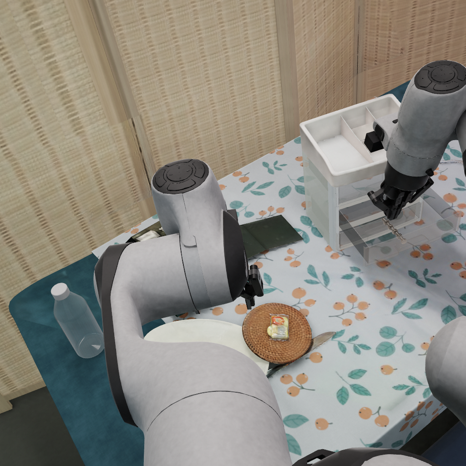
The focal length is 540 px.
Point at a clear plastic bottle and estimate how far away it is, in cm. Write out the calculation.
Pixel: (70, 320)
Opposite edges: (64, 333), (94, 317)
Size in pixels = √((94 - 64)² + (333 - 317)²) = 34 px
Physical size ≈ 6.2 cm
Depth = focal length · physical size / size in pixels = 540 · 6.2 / 34 = 98.5 cm
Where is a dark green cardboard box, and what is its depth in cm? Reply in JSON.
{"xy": [256, 237], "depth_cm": 123.7}
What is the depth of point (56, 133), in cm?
129.0
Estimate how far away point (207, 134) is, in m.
1.45
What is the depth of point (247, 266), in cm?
66.6
